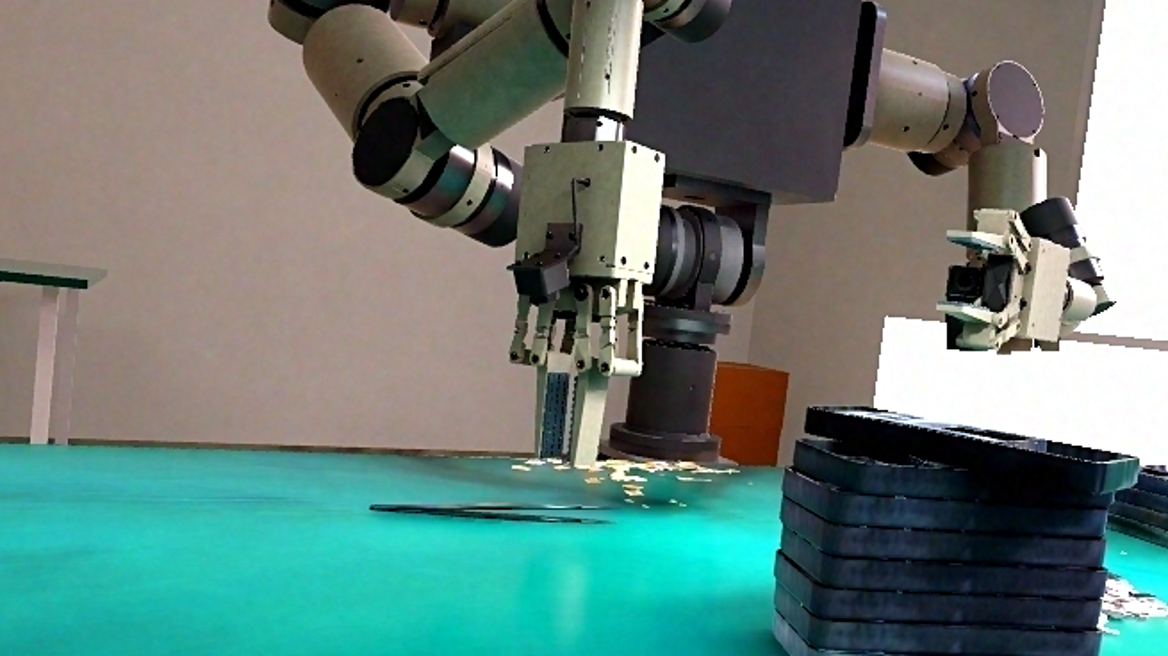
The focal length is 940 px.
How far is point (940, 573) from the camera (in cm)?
37.1
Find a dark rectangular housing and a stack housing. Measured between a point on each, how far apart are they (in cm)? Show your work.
Dark rectangular housing: at (890, 426), depth ≈ 39.3 cm
Stack housing: at (1135, 498), depth ≈ 74.0 cm
Offset in the image plane ≈ 27.9 cm
Depth offset = 74.0 - 39.3 = 34.7 cm
Total distance = sqrt(offset in the image plane^2 + depth offset^2) = sqrt(27.9^2 + 34.7^2) = 44.5 cm
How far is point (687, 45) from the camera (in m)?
1.002
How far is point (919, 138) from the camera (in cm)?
123.6
